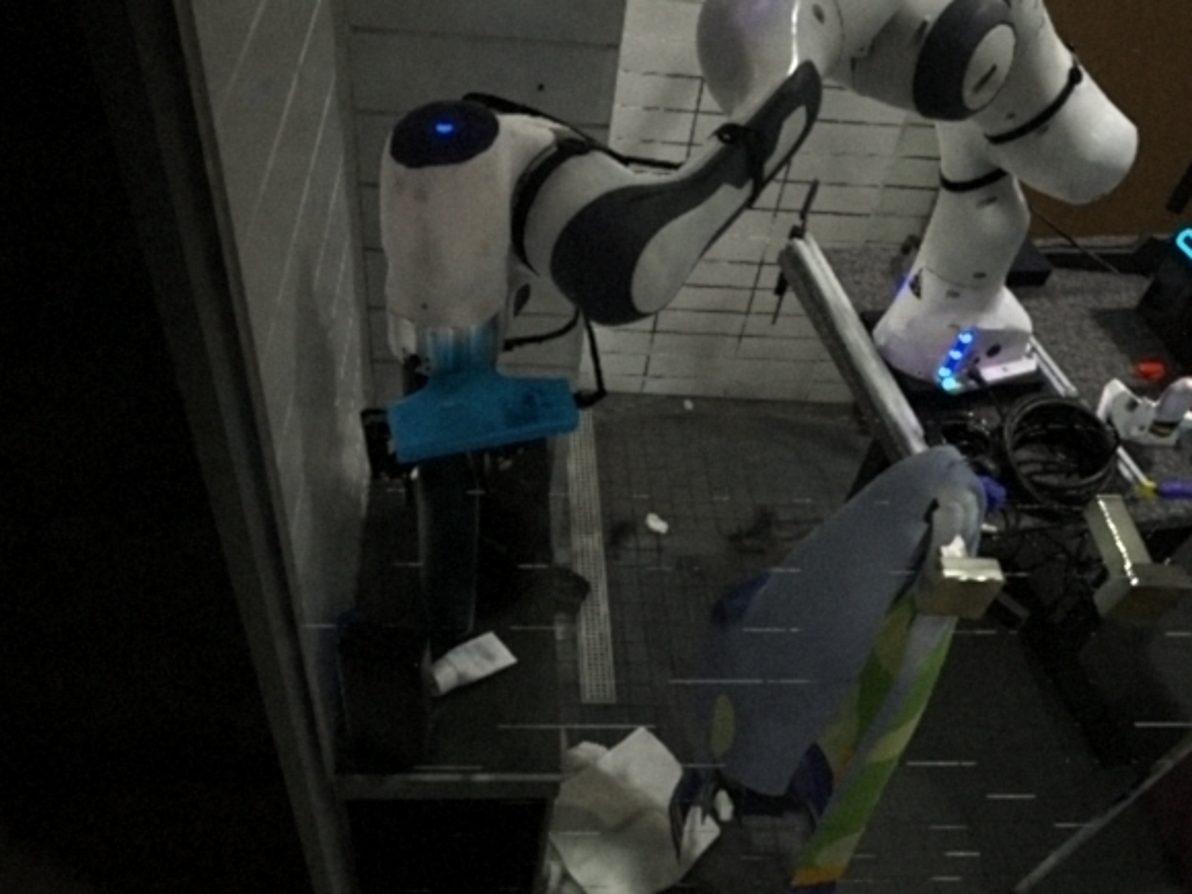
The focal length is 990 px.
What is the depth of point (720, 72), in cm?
74.8
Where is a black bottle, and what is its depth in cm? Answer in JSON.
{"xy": [403, 722], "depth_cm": 84.7}
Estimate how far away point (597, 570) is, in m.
2.242
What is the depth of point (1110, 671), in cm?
222.5
